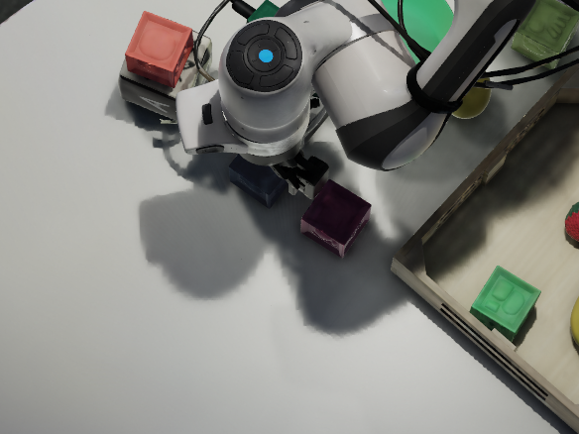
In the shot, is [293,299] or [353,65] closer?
[353,65]

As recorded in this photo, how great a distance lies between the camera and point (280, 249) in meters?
2.50

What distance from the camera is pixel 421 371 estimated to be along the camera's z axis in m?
2.47

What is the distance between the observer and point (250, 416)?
8.050ft

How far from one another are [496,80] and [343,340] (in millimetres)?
337

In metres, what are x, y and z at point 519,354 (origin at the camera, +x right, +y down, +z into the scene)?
(0.241, 0.144, 2.471)

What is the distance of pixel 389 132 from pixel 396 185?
35.6 centimetres

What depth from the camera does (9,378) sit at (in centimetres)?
246.1

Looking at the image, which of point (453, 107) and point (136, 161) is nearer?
point (453, 107)

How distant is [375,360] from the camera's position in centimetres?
247.3

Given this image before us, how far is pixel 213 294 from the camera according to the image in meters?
2.49

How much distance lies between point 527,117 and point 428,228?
164 millimetres

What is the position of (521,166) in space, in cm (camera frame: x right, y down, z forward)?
(25.0, -5.4, 252.9)

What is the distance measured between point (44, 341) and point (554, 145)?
58.7 centimetres

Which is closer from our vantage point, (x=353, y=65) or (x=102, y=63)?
(x=353, y=65)

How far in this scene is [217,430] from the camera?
2.45 meters

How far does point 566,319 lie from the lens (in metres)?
2.48
